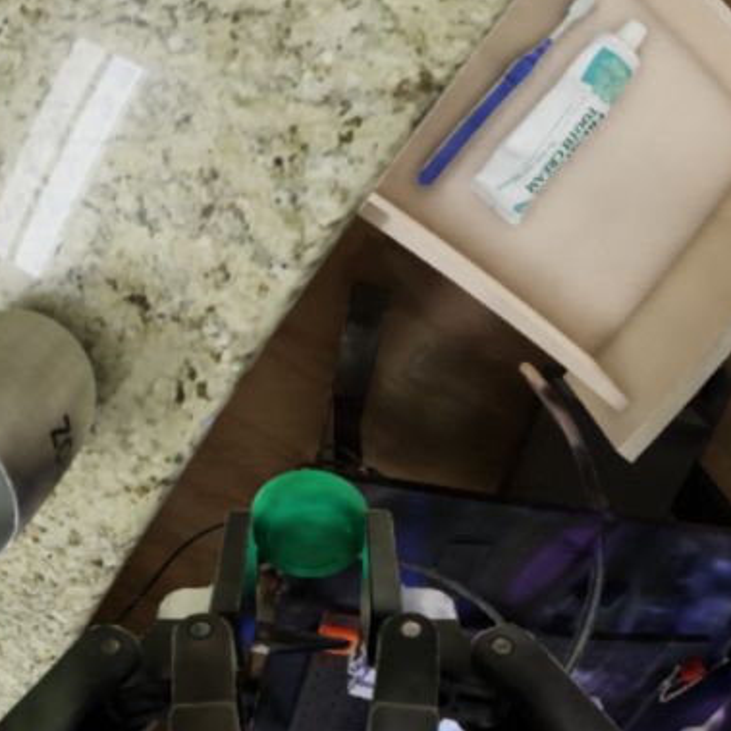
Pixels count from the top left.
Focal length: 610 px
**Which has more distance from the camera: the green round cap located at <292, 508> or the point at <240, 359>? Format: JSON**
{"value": "point at <240, 359>"}

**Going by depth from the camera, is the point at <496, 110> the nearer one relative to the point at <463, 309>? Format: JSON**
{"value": true}

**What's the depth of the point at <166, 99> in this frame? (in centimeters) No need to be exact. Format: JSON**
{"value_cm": 24}

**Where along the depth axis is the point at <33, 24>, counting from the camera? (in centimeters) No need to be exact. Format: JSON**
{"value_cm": 22}

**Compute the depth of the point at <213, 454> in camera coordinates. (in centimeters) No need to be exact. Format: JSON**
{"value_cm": 128}

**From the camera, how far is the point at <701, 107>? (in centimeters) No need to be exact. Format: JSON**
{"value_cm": 38}

